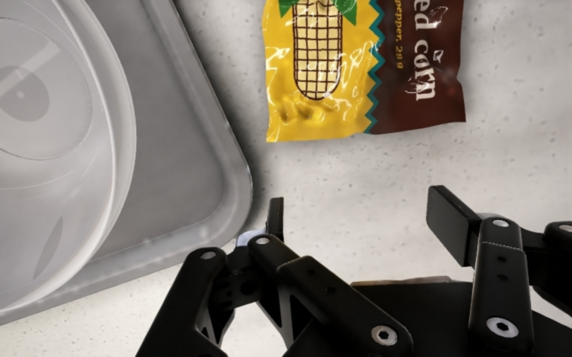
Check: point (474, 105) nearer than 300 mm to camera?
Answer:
Yes
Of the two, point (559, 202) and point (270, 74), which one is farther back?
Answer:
Point (559, 202)
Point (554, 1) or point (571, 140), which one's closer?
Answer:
Point (554, 1)
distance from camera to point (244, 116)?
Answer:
226 mm
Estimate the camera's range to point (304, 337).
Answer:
82 mm
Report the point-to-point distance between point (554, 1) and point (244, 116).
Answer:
204 mm
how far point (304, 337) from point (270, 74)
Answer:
158 mm
